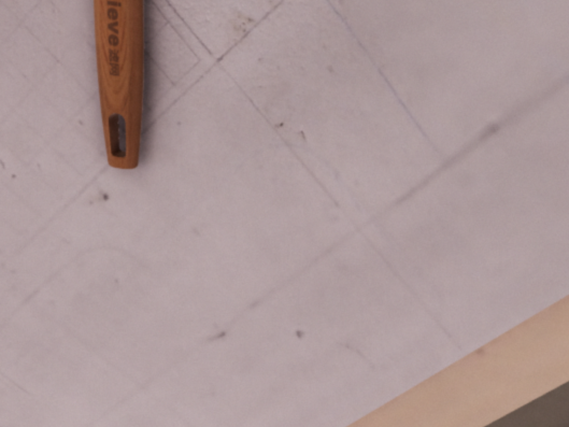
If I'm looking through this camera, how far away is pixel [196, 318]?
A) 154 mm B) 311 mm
B)
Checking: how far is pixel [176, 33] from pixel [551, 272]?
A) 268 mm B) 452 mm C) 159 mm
A)
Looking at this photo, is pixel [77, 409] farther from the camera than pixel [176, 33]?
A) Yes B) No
A)
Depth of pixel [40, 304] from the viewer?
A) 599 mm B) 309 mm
B)
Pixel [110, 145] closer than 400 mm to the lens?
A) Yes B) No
A)
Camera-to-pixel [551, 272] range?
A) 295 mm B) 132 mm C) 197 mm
A)
